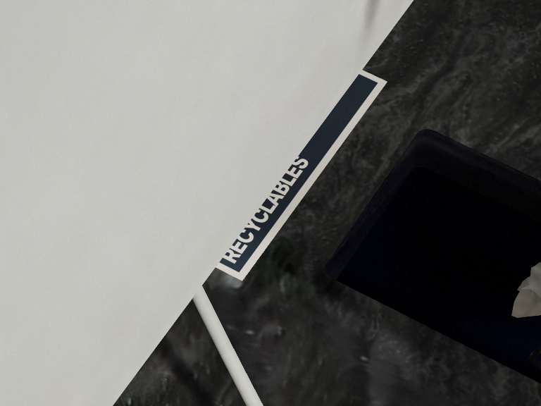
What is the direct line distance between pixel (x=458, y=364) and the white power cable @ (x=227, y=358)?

0.147 meters.

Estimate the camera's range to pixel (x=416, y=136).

1.140 meters.

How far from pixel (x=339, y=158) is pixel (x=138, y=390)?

0.206 meters.

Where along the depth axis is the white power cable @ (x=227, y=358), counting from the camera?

0.975 meters.

